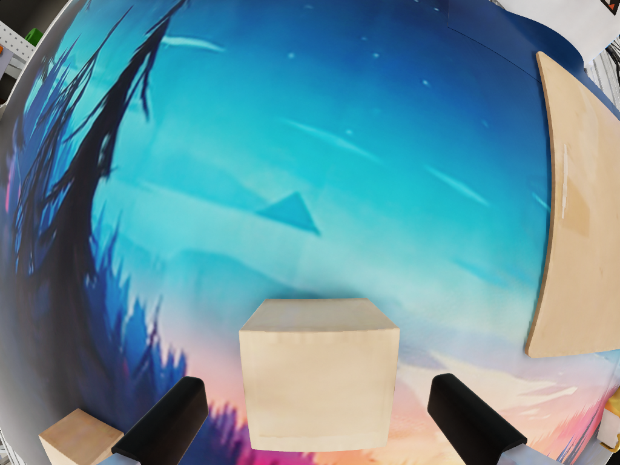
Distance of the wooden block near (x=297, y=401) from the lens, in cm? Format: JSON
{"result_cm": 8.7}
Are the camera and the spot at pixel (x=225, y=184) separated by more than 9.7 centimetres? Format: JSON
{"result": true}
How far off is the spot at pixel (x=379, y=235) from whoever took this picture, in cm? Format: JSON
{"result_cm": 14.8}
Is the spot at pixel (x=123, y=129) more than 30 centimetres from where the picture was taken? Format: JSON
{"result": false}
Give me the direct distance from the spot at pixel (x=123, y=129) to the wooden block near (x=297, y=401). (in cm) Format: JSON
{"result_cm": 20.3}
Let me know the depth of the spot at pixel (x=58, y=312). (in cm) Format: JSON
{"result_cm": 14.6}
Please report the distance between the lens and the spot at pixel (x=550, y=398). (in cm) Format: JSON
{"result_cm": 14.1}
